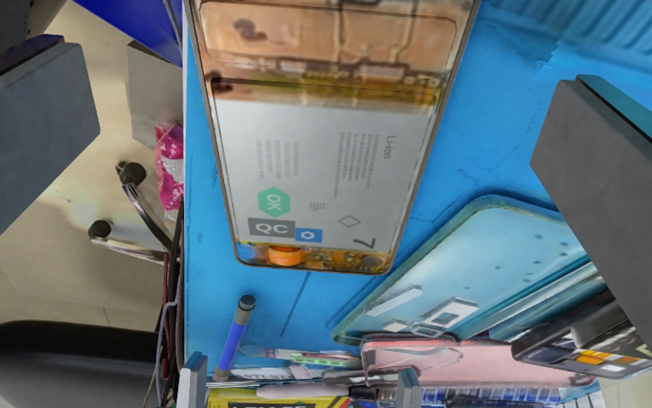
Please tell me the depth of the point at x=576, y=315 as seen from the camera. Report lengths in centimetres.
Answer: 22.7 centimetres
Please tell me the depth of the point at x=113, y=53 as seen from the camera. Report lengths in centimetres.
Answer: 100.5 centimetres
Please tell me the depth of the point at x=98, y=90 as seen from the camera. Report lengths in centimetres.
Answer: 108.9 centimetres
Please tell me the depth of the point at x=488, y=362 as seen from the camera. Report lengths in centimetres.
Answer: 31.1 centimetres
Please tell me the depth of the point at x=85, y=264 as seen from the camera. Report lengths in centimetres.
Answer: 177.6 centimetres
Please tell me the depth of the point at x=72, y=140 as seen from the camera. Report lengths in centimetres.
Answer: 8.1 centimetres
